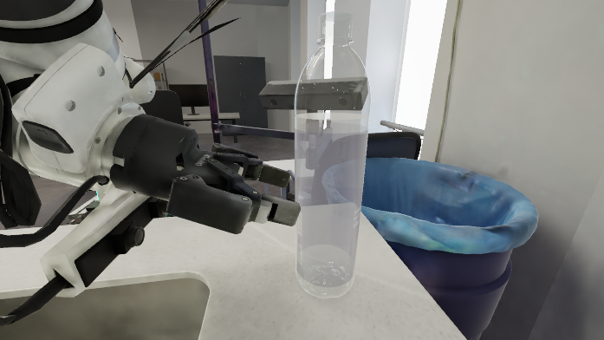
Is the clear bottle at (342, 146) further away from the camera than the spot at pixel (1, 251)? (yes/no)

No.

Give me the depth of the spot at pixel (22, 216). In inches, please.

6.2 inches.

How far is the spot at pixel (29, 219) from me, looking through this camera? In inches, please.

6.4 inches.

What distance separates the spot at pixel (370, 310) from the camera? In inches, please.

9.8 inches.

